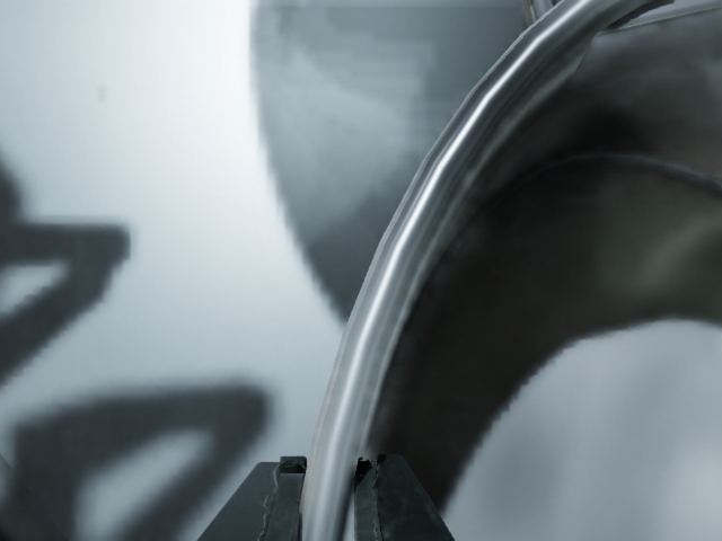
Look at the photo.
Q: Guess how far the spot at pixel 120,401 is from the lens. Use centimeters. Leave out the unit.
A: 23.3
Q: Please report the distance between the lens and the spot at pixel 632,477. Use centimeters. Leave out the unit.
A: 14.1
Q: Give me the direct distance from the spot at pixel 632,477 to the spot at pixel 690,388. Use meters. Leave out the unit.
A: 0.017
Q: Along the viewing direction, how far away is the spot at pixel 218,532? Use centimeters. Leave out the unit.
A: 7.9
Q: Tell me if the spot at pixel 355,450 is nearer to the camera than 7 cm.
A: no
